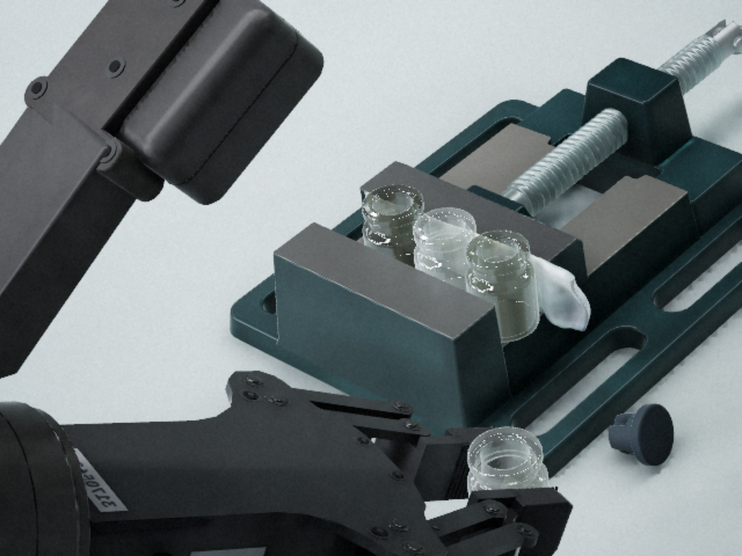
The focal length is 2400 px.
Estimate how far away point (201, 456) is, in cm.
57.9
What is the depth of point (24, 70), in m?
0.96
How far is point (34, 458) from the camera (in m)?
0.53
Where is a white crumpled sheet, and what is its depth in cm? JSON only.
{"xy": [553, 280], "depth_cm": 73.8}
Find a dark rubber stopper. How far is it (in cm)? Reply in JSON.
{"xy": [626, 433], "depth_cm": 72.7}
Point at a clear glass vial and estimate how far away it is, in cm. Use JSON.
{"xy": [514, 301], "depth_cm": 73.6}
